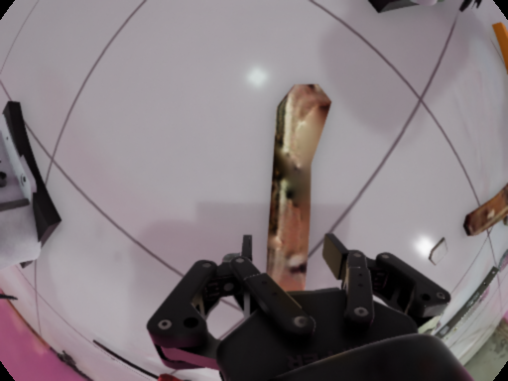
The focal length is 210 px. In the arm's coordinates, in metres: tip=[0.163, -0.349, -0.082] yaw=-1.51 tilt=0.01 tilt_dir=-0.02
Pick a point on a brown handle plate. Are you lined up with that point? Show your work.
Brown handle plate: at (482, 213)
Spot straight below the gripper: (286, 237)
Error right in the image ~ 0.305 m
Error up in the image ~ 0.010 m
Image right, in the arm's axes = (cos(yaw), sin(yaw)) = (cos(-1.51), sin(-1.51)) = (0.061, -0.998)
Image up, in the arm's axes = (-sin(yaw), cos(yaw)) = (0.998, 0.061)
Move = error right * image right + error up * image up = 0.305 * (0.061, -0.998) + 0.010 * (0.998, 0.061) = (0.029, -0.304) m
Target = tip + move = (0.163, -0.349) + (0.029, -0.304) = (0.192, -0.653) m
Distance to move = sqrt(0.029**2 + (-0.304)**2) = 0.305 m
Lined up (within 0.02 m)? 0.305 >= 0.02, so no
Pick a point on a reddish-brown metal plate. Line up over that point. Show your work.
Reddish-brown metal plate: at (293, 129)
Spot straight below the gripper: (286, 237)
Error right in the image ~ 0.002 m
Error up in the image ~ 0.091 m
Image right, in the arm's axes = (cos(yaw), sin(yaw)) = (cos(-1.51), sin(-1.51)) = (0.061, -0.998)
Image up, in the arm's axes = (-sin(yaw), cos(yaw)) = (0.998, 0.061)
Move = error right * image right + error up * image up = 0.002 * (0.061, -0.998) + 0.091 * (0.998, 0.061) = (0.091, 0.004) m
Target = tip + move = (0.163, -0.349) + (0.091, 0.004) = (0.254, -0.345) m
Distance to move = sqrt(0.091**2 + 0.004**2) = 0.091 m
Lined up before the move (within 0.02 m)? 0.091 >= 0.02, so no
